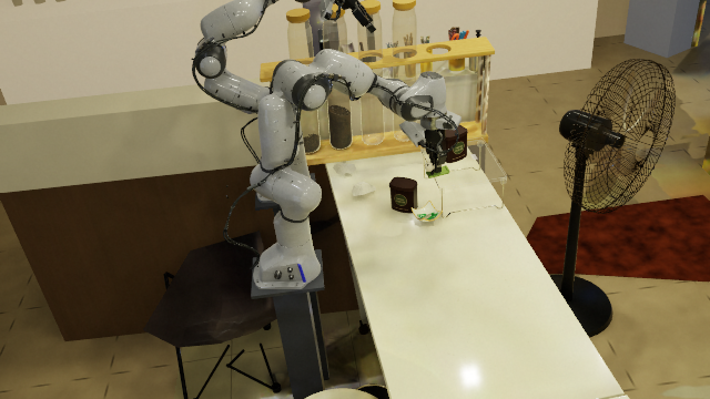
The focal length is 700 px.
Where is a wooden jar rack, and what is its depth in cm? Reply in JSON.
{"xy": [487, 50], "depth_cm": 270.4}
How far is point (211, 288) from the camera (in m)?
3.235
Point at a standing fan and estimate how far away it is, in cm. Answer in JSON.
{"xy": [596, 144], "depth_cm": 270.9}
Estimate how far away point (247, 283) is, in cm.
324.5
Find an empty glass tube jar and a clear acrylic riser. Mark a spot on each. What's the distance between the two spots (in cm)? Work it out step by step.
Empty glass tube jar: pixel (408, 37), depth ≈ 267.1 cm
Clear acrylic riser: pixel (462, 173), depth ≈ 249.7 cm
Gap in the image plane ≈ 55.7 cm
Depth gap = 267.1 − 249.7 = 17.4 cm
Total distance = √(gap in the image plane² + depth gap²) = √(55.7² + 17.4²) = 58.4 cm
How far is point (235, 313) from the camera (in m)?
3.147
